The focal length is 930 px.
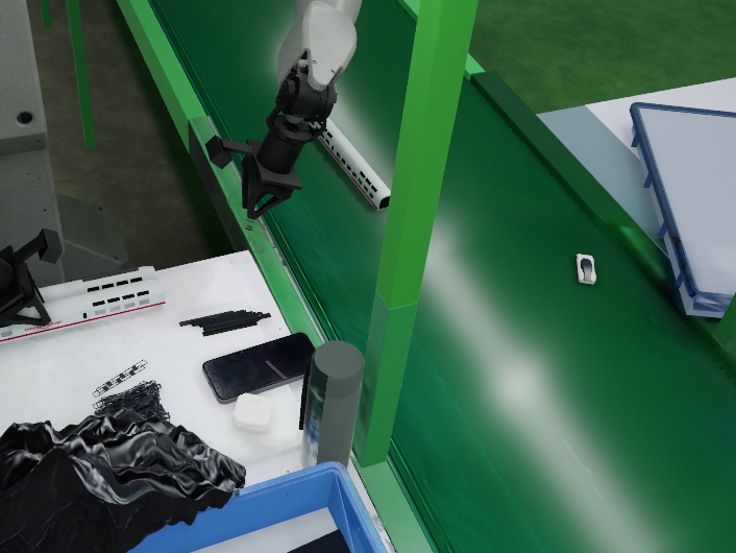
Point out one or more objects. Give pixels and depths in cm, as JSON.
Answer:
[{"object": "dark grey cylinder", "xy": [336, 429], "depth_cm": 118.2}, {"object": "black plastic bag", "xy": [53, 534], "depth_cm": 103.2}, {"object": "black smartphone", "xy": [244, 369], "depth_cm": 135.3}, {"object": "white train car shell", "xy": [60, 314], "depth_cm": 134.8}]

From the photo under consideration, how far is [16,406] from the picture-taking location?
4.198ft

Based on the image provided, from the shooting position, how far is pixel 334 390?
112.9 centimetres

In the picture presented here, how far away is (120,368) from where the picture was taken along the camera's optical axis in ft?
4.413

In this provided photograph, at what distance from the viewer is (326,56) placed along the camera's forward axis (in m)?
1.318

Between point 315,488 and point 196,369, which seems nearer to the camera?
point 315,488

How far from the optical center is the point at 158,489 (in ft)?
3.581

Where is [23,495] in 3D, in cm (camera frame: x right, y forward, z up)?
(-36.6, 98.6, -23.2)

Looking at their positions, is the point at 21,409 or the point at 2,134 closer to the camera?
the point at 21,409

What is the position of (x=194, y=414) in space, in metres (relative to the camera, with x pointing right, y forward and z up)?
(-0.243, 1.302, -0.193)

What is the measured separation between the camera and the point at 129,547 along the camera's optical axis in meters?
1.068

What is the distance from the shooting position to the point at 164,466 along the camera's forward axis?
113.0cm

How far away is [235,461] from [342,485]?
0.148 metres

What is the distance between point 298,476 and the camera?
1.176 meters

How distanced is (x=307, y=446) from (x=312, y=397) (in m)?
0.102

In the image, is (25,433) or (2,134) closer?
(25,433)

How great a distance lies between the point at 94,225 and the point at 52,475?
1.242 metres

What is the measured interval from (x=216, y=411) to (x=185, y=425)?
0.048 metres
